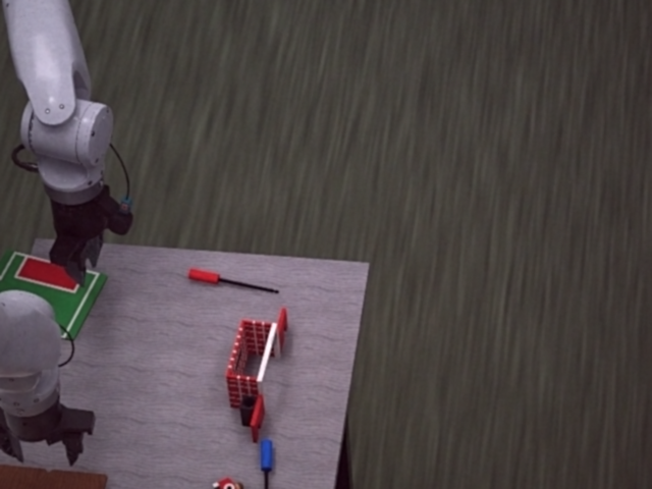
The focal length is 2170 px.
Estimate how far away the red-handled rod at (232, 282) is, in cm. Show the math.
True span ≈ 12.4 cm
Endpoints: (188, 273), (279, 292)
Apparent span = √((279 - 188)² + (292 - 273)²) = 93 px
Depth = focal length · true span / apparent span = 2170 · 12.4 / 93 = 289.3 cm
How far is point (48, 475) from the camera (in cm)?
271.4
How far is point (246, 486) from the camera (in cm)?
269.3
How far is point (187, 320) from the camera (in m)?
2.86
